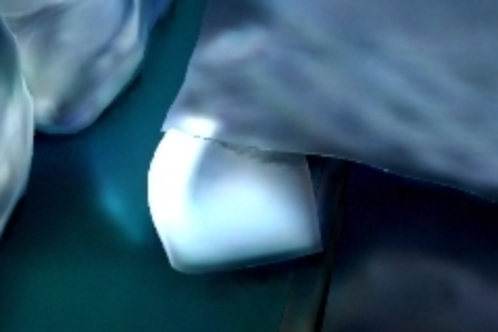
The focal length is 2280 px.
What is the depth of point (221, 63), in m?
1.199
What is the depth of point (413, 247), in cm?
112.2
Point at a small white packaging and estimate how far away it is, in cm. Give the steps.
Pixel: (238, 226)
Endpoints: (150, 208), (312, 182)
Span in the image = √((312 - 150)² + (208 - 182)²) = 164 px
True span ≈ 8.8 cm
Depth = focal length × true span / span in the image = 2280 × 8.8 / 164 = 122.3 cm
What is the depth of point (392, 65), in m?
1.168
